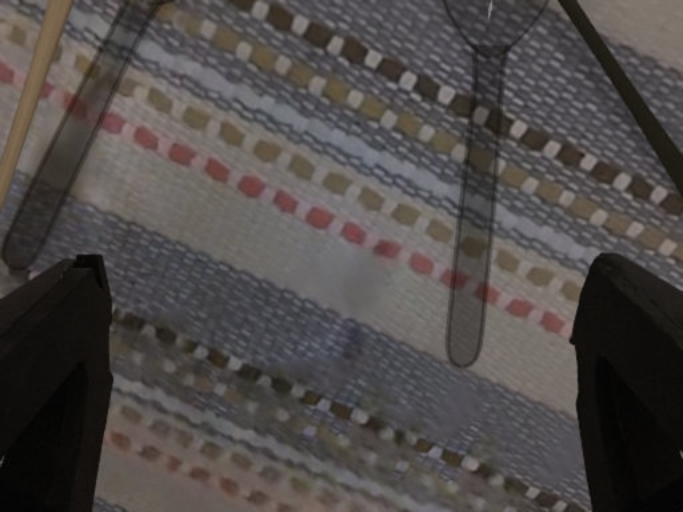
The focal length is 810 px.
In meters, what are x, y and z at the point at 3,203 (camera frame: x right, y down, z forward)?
(-0.125, -0.020, 0.298)

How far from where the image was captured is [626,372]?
0.089m

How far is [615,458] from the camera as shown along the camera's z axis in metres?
0.096

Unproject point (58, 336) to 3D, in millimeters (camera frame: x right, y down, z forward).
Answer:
(-31, 9, 89)

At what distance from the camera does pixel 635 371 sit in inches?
3.39

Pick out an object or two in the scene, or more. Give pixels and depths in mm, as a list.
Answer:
- clear plastic spoon (64, 140): 280 mm
- black spoon (612, 68): 251 mm

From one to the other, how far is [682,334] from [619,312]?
0.013 metres

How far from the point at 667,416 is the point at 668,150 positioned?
20.7 centimetres

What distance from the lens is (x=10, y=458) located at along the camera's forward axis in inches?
3.74

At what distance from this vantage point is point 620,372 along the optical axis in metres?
0.091

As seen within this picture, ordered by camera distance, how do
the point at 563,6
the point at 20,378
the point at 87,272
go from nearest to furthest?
the point at 20,378, the point at 87,272, the point at 563,6

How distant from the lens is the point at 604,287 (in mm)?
96

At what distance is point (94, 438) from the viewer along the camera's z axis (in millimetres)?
102

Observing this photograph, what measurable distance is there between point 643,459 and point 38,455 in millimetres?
71

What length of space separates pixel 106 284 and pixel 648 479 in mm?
72

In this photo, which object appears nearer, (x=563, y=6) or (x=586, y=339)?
(x=586, y=339)

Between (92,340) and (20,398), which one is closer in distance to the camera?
(20,398)

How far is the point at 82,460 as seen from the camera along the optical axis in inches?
3.83
